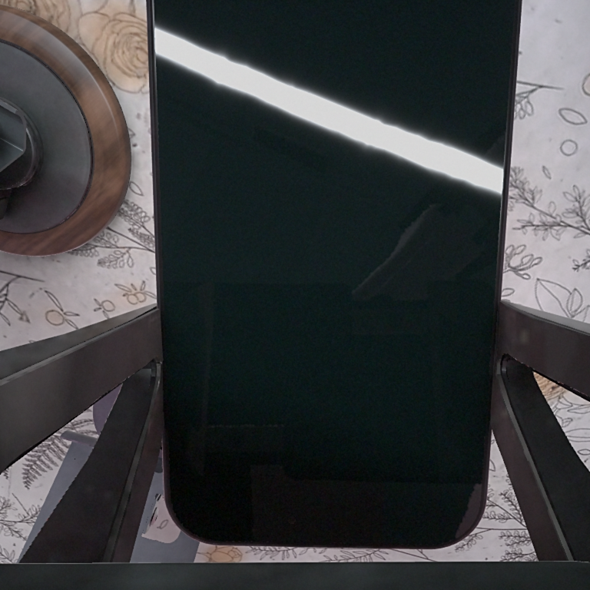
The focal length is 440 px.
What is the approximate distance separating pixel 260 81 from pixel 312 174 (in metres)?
0.020

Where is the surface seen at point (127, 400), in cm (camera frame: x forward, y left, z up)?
(8.9, 3.4, -2.1)

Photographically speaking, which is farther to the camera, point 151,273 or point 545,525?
point 151,273

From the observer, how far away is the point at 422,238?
9.0 centimetres

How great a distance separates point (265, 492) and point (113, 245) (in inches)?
5.49

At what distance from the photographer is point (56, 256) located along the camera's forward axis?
0.200m

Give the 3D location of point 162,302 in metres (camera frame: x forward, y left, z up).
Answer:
(0.092, 0.028, -0.002)

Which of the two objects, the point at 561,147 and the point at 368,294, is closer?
the point at 368,294

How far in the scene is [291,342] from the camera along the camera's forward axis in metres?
0.093

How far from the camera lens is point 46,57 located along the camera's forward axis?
0.160m

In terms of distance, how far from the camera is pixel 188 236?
0.090 m

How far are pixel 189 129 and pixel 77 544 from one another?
7.6 cm

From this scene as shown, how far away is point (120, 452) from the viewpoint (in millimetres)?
82

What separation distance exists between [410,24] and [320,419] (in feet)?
0.264

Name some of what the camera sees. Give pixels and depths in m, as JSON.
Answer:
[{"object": "black phone", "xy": [323, 160], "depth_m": 0.088}]

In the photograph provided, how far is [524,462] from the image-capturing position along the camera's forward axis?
8.2 cm

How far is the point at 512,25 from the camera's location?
8.4 cm
